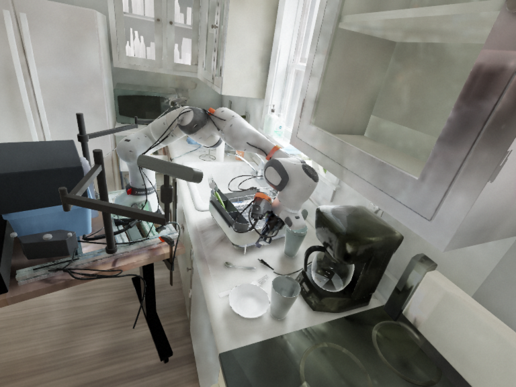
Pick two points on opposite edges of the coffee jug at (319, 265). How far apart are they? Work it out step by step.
Actual size ~ 17.5 cm
Edge pixels: (303, 255), (348, 282)
Size in pixels = sqrt((348 - 303)**2 + (282 - 255)**2) = 52 px
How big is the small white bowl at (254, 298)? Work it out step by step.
Actual size ~ 13.7 cm
Edge pixels: (228, 301), (269, 301)
Size in pixels = 269 - 228 = 41 px
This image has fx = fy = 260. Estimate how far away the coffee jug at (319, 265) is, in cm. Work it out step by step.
Depth = focal length * actual size / size in pixels = 260 * 17.5 / 52 = 87.5 cm
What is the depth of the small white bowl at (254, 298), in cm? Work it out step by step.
Depth = focal length * actual size / size in pixels = 260 * 13.7 / 41 = 86.9 cm
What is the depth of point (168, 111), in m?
2.441
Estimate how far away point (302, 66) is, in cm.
157.6
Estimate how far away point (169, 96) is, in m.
2.384
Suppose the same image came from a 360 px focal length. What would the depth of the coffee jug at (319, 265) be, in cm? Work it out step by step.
Depth = focal length * actual size / size in pixels = 360 * 17.5 / 52 = 121.2 cm
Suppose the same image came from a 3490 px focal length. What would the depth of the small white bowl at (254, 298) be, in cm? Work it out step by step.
Depth = focal length * actual size / size in pixels = 3490 * 13.7 / 41 = 1166.2 cm
